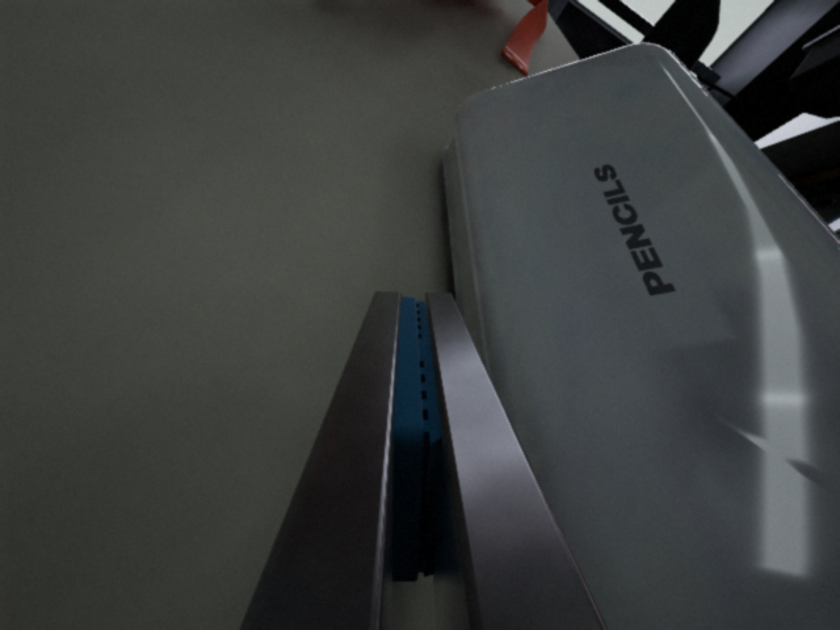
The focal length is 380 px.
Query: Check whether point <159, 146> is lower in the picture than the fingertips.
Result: No.
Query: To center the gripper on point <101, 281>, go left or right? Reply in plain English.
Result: left
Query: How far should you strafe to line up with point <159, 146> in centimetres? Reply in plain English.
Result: 8.1 cm left to line up with point <159, 146>.
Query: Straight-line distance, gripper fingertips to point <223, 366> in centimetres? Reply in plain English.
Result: The fingertips are 5.0 cm from point <223, 366>.
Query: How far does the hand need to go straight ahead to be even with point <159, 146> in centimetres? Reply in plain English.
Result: About 5.9 cm along the axis.
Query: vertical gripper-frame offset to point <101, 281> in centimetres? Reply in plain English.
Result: Around 1.0 cm up, I think.
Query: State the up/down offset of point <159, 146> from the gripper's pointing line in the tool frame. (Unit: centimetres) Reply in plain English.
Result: About 4.4 cm up.
